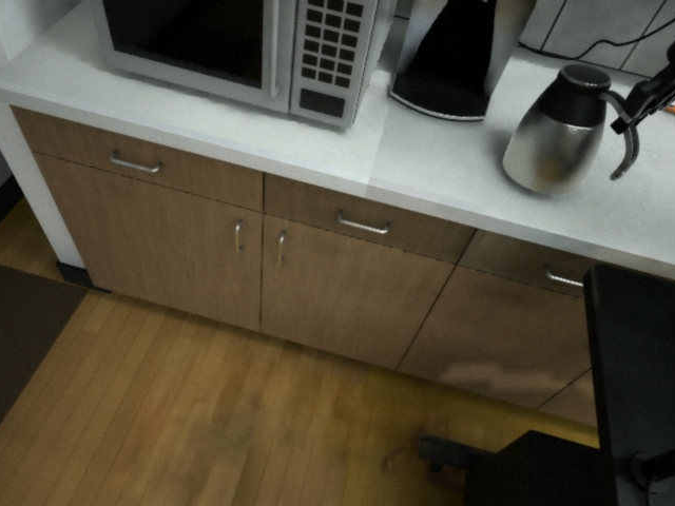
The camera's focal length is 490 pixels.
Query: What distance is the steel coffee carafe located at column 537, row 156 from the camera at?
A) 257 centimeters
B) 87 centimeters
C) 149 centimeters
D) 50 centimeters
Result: B
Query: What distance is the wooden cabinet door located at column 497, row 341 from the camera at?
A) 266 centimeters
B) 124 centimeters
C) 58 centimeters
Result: B
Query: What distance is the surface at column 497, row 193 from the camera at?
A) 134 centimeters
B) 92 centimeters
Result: B
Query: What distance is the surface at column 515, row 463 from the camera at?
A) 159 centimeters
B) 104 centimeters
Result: B
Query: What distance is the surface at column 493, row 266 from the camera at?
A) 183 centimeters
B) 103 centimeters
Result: B
